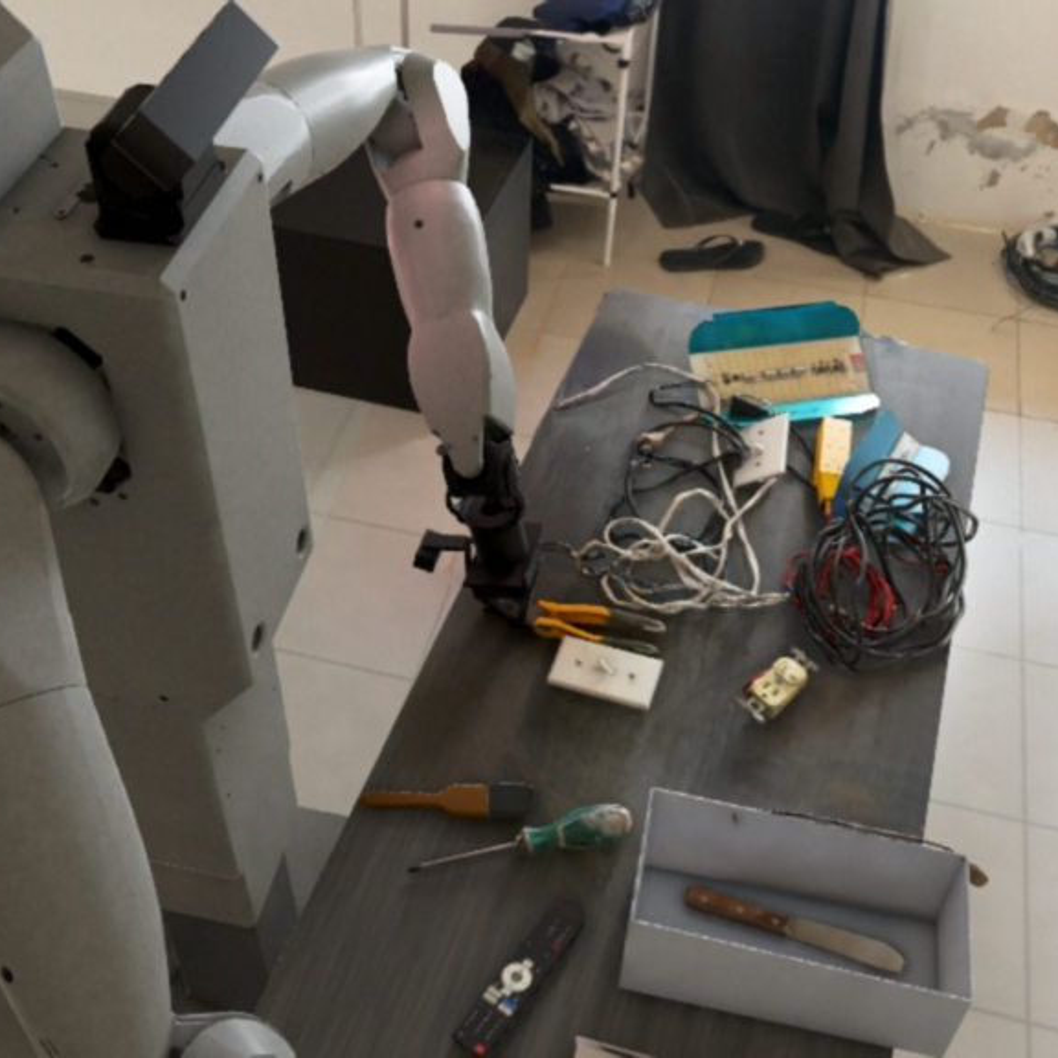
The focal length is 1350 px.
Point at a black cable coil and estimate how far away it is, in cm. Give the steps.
Location: (840, 526)
Edges: (820, 532), (962, 615)
Span in the image = sqrt((962 - 820)^2 + (615 - 532)^2) = 164 px
Real span: about 18.5 cm
Depth = focal length * real span / span in the image = 1350 * 18.5 / 164 = 152.3 cm
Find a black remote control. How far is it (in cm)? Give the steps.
Location: (502, 1007)
Edges: (467, 1050), (578, 902)
Span in the image = sqrt((578 - 467)^2 + (1050 - 902)^2) = 185 px
Real span: about 17.7 cm
Depth = focal length * real span / span in the image = 1350 * 17.7 / 185 = 129.2 cm
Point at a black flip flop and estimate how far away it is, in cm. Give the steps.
Location: (731, 252)
Edges: (657, 258), (765, 251)
Span in the image = sqrt((765 - 657)^2 + (258 - 251)^2) = 108 px
Real span: about 27.2 cm
Depth = focal length * real span / span in the image = 1350 * 27.2 / 108 = 340.0 cm
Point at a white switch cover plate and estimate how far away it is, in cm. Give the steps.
Location: (610, 687)
Edges: (554, 658), (655, 686)
Span in the image = sqrt((655 - 554)^2 + (686 - 658)^2) = 105 px
Real span: about 11.4 cm
Depth = focal length * real span / span in the image = 1350 * 11.4 / 105 = 146.6 cm
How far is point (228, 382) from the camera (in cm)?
99.4
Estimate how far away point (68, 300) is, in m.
0.890
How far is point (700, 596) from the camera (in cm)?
156.4
